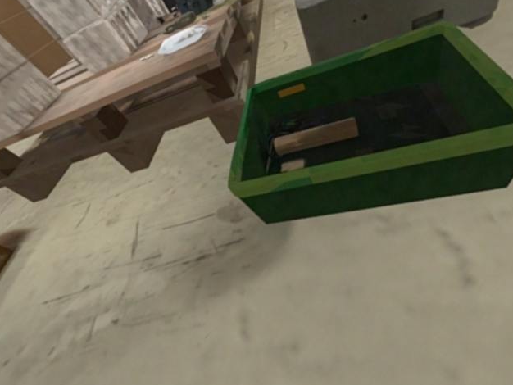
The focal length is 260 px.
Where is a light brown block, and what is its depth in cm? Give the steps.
Position in the image: (335, 129)
Endpoints: (274, 146), (356, 126)
Size in pixels = sqrt((356 - 274)**2 + (146 - 126)**2) = 84 px
Physical size ~ 18.0 cm
Distance from the camera = focal length * physical size / size in pixels = 260 * 18.0 / 84 = 55.7 cm
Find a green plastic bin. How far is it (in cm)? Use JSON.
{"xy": [505, 122], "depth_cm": 40.9}
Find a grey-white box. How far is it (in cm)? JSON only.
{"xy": [92, 0], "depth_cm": 79.6}
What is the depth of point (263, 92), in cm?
69.6
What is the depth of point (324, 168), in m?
0.415
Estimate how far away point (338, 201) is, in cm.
49.2
